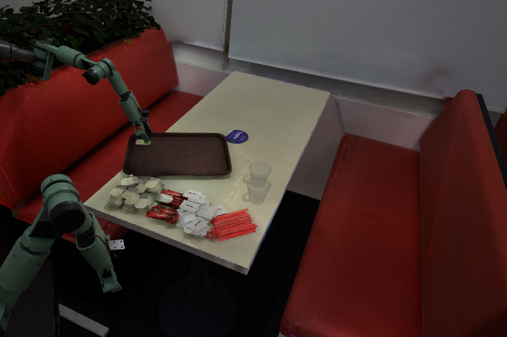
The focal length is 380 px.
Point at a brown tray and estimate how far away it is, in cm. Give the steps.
Location: (191, 151)
Edge pixels: (126, 154), (229, 154)
Apparent size = 229 - 126 = 103 px
Real size: about 41.9 cm
Depth = focal length * real size / apparent size = 380 * 41.9 / 103 = 154.6 cm
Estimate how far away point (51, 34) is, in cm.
235.0
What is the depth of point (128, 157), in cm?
149.6
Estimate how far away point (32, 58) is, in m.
1.467
